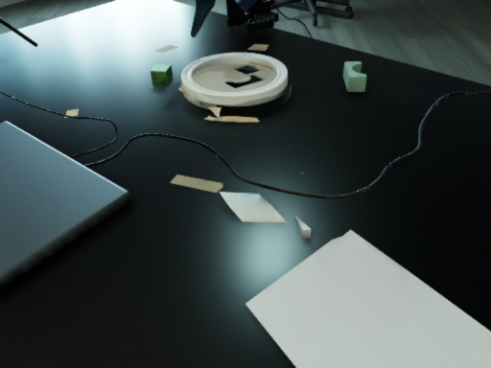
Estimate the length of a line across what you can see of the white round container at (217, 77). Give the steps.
Actual span ≈ 19.0 cm
Edge pixels: (182, 84), (291, 84)
Span in the image = 291 - 182 = 109 px
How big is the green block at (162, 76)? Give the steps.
Actual span ≈ 3.8 cm
Edge pixels: (162, 64), (162, 86)
Span in the image = 86 - 64 = 22 px
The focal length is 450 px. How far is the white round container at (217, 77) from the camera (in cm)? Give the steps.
Depth = focal length * actual span / span in the image = 450 * 19.0 / 109 = 78.4 cm
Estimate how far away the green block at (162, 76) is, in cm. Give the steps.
Depth = focal length * actual span / span in the image = 450 * 3.8 / 22 = 77.7 cm
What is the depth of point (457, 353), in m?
0.372
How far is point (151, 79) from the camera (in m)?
0.813
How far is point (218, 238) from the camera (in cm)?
49.0
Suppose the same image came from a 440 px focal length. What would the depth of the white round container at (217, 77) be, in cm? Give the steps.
Depth = focal length * actual span / span in the image = 440 * 19.0 / 109 = 76.7 cm
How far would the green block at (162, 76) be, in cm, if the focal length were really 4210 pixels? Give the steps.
Depth = focal length * actual span / span in the image = 4210 * 3.8 / 22 = 727.2 cm
